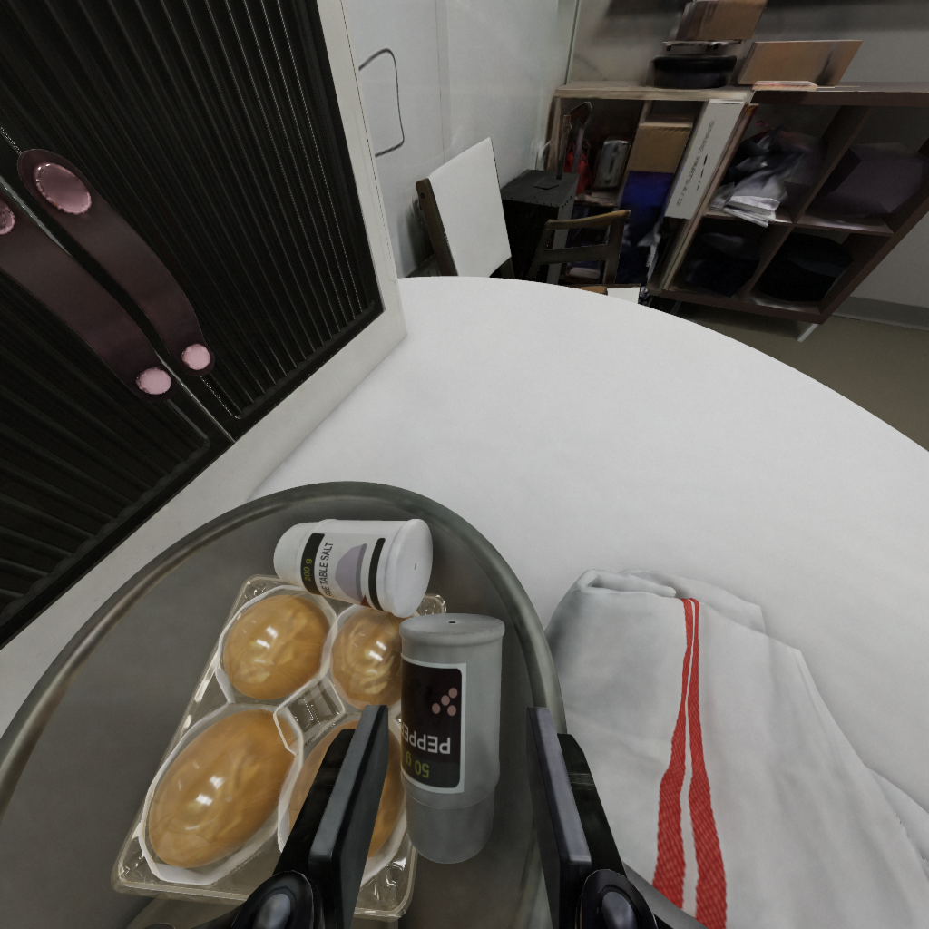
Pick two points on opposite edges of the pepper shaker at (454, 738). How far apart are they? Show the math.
Actual size ~ 3.6 cm
Edges: (400, 738), (498, 738)
Size in pixels = 498 - 400 = 98 px
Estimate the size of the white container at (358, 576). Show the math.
Actual size ~ 7.4 cm
Edges: (275, 568), (431, 568)
Size in pixels = 431 - 275 = 156 px
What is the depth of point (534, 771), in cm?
8.4
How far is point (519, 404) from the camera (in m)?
0.317
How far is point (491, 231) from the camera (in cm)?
101.1
